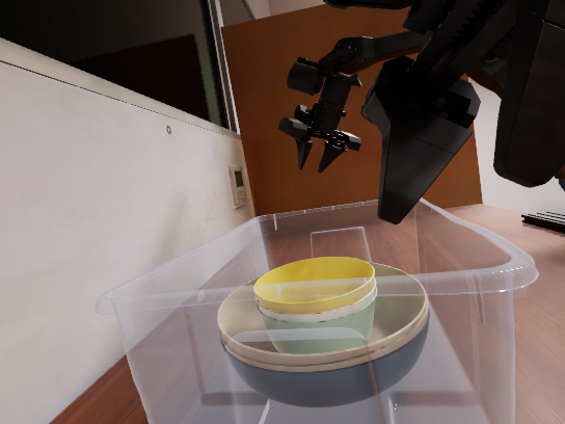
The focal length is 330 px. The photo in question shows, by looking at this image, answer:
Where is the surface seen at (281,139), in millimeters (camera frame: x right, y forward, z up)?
(-1, 1176, 267)

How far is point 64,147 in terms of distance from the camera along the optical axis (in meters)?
0.389

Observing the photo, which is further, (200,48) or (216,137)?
(200,48)

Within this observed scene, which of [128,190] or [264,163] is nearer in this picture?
[128,190]

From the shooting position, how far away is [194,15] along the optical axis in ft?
3.395

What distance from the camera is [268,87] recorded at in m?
1.149

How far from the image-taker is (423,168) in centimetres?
17.0

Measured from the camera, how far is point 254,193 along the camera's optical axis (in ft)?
4.019

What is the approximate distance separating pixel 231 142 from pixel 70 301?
2.503ft

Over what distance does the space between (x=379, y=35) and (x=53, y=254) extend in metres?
1.122

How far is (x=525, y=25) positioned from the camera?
7.5 centimetres

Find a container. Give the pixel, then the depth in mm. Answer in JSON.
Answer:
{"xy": [321, 388], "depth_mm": 222}

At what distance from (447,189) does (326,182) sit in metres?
0.422

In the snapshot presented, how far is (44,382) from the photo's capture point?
33.4 centimetres

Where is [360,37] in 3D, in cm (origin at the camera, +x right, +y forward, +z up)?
(15.3, 60.9, 33.9)

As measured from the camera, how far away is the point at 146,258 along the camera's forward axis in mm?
525

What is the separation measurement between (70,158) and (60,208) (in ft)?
0.209

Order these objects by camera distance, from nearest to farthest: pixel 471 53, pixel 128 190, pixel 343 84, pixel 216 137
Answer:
pixel 471 53, pixel 128 190, pixel 343 84, pixel 216 137
